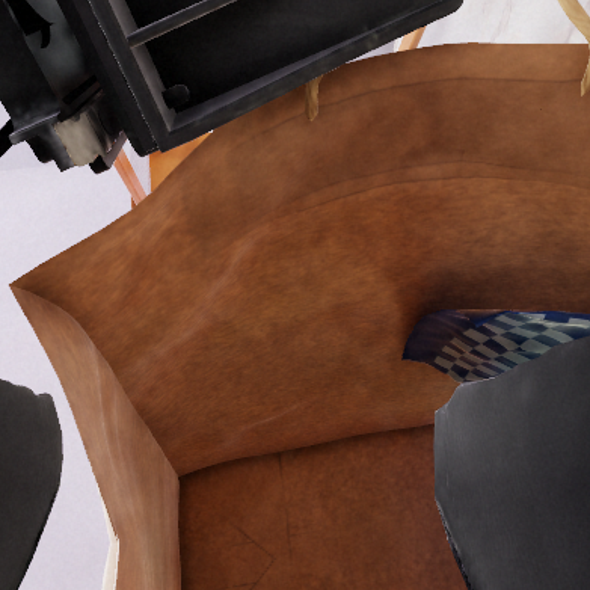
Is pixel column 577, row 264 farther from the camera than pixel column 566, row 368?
Yes.
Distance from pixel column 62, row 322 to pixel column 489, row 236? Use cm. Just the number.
15.6
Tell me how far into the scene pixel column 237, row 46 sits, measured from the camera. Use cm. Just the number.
14.1
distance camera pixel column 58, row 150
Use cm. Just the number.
11.5
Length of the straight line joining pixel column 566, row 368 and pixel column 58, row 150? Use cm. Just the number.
10.2
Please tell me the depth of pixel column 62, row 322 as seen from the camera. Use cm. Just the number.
14.3
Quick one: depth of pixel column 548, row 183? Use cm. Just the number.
19.7
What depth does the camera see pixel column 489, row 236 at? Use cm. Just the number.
22.8
